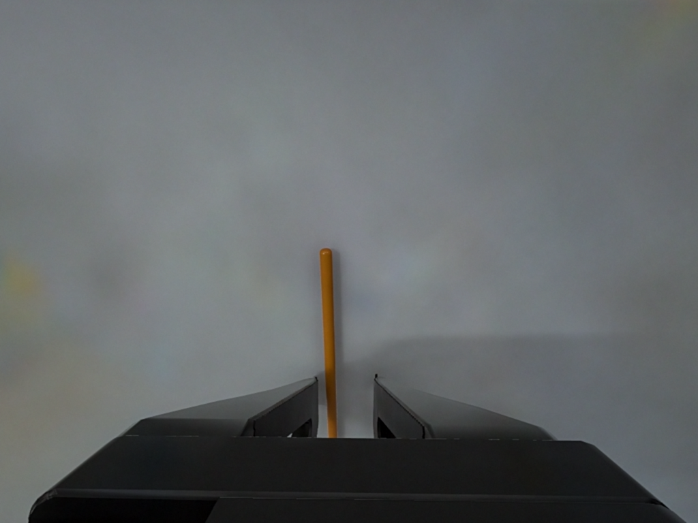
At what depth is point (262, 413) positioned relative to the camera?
0.051 metres

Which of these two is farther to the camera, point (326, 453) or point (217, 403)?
point (217, 403)

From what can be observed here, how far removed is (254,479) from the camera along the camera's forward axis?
3.2 cm

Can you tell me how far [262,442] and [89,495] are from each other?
0.018m

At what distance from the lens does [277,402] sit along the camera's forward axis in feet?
0.200

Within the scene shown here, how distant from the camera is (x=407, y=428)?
54 millimetres

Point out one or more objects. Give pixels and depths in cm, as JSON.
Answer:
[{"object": "orange stick", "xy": [327, 325], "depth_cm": 10.0}]

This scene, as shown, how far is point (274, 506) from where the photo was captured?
2.8cm

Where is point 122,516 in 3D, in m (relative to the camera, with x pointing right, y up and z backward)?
(-0.024, -0.027, -0.030)

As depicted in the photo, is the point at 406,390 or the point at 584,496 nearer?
the point at 584,496

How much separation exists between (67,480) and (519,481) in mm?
49

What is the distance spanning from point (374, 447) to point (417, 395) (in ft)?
0.118

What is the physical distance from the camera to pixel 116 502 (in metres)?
0.030

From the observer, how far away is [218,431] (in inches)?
1.68

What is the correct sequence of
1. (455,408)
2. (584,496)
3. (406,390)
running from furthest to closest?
(406,390), (455,408), (584,496)

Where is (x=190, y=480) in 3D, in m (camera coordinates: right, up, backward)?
(-0.017, -0.024, -0.032)

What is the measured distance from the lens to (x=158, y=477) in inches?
1.27

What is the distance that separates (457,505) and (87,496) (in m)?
0.038
